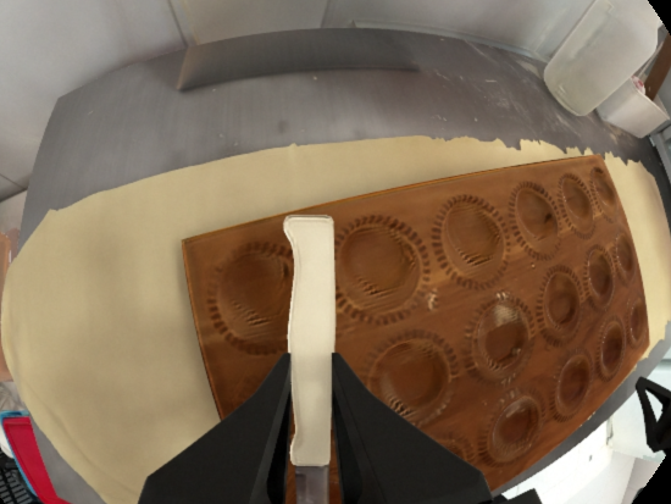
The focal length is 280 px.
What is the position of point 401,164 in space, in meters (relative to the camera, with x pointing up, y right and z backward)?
(0.062, 0.048, -0.190)

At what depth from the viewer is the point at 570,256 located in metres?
0.17

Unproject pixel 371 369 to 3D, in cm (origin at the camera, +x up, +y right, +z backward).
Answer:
(-6.1, 1.9, -13.8)

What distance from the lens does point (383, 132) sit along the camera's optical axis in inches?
7.78

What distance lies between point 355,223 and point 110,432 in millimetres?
232

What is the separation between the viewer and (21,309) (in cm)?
13.5

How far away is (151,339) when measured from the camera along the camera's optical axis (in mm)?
149

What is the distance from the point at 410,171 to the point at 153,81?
25.1 cm

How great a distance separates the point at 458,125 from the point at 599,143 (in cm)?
25.3

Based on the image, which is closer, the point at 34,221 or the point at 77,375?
the point at 77,375

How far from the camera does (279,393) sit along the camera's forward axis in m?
0.07

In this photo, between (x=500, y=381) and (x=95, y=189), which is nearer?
(x=500, y=381)

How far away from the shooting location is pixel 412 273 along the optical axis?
151 mm

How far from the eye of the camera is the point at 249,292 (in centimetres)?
14.8

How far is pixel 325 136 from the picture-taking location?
19.2 centimetres

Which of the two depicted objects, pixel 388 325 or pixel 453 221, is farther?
pixel 453 221

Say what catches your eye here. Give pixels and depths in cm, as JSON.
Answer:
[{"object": "white spray bottle", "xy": [577, 73], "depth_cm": 18.6}, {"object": "white handled knife", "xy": [312, 458], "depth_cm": 9.1}]

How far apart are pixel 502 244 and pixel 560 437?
165 mm
